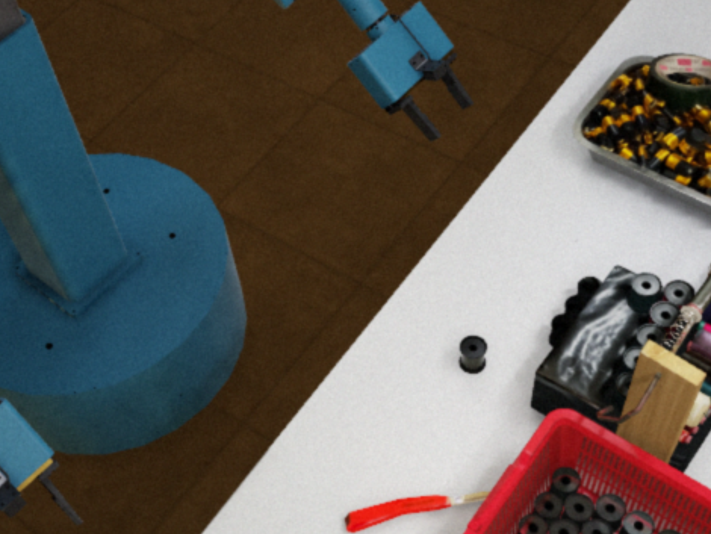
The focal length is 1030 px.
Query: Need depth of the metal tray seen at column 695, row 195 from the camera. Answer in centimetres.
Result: 125 cm
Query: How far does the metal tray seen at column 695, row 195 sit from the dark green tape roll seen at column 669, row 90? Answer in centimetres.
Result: 14 cm
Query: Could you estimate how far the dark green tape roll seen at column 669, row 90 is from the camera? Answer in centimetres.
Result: 128 cm
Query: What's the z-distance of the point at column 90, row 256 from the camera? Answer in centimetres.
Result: 179 cm
